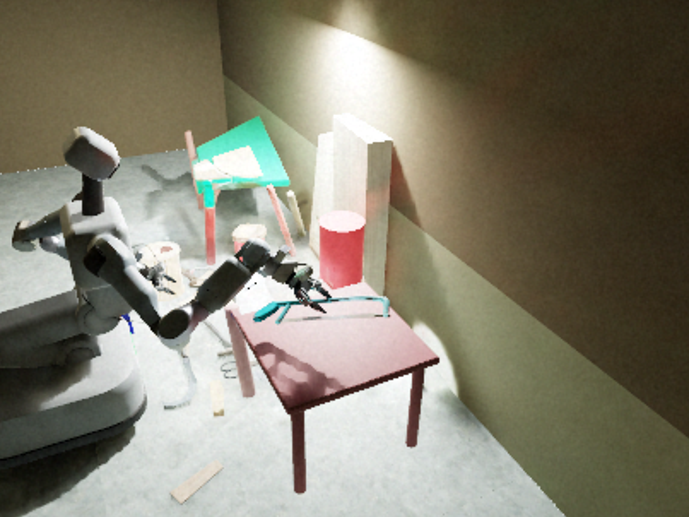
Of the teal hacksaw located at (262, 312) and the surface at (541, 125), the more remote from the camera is the teal hacksaw located at (262, 312).
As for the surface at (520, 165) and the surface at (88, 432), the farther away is the surface at (88, 432).
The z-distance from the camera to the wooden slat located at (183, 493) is 1.9 m.
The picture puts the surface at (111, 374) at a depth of 2.0 m.
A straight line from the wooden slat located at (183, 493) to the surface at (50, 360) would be 0.7 m long.
